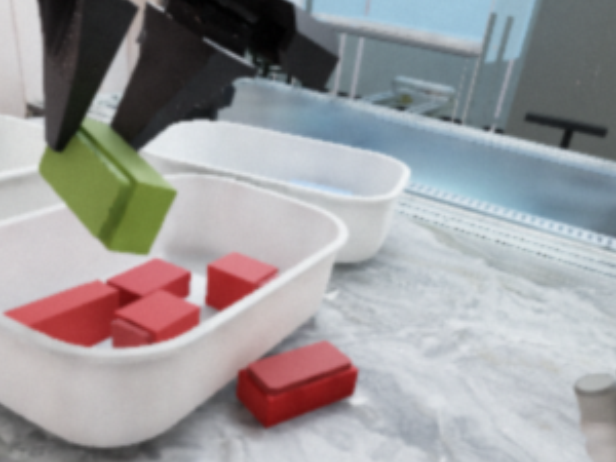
The 3D distance between the red rectangular block @ (300, 393) and the green rectangular block @ (95, 177) comes to 16 cm.
The red rectangular block @ (300, 393) lies at roughly 32 cm from the camera.
Along the camera's viewing axis, the green rectangular block @ (95, 177) is 24 cm out.
